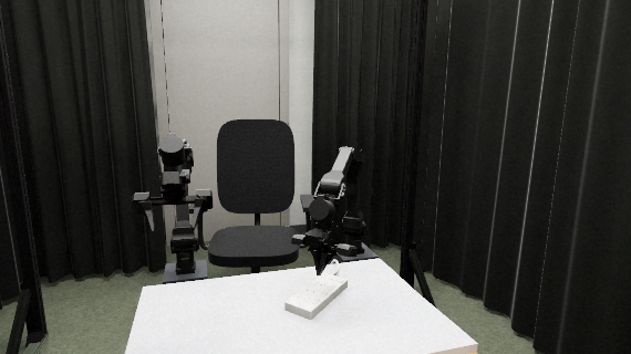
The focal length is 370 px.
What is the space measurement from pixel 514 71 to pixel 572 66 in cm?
35.1

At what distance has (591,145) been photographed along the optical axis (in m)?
1.564

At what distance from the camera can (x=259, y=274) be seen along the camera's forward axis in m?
1.234

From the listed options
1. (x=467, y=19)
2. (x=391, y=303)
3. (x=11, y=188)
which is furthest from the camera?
(x=467, y=19)

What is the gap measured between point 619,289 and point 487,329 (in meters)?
0.751

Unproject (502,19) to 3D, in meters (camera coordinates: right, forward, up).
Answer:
(0.996, 2.039, 0.847)

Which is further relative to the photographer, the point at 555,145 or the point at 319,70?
the point at 319,70

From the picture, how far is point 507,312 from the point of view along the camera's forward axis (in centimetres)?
218.0

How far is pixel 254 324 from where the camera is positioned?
966 millimetres

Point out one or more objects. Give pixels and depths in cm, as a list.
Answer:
- white power strip [309,304]: 101.7 cm

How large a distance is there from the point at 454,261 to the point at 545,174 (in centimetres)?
89.8

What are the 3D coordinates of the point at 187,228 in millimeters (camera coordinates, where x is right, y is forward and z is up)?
(-417, 1199, -167)

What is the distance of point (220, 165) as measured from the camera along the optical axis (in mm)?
2171

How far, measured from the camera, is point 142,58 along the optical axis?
2.338 m

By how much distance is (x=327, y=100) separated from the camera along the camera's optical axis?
9.096ft

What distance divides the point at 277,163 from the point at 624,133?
1.585 m

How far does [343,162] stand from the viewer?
115.9 centimetres

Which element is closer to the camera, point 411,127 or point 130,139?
point 411,127
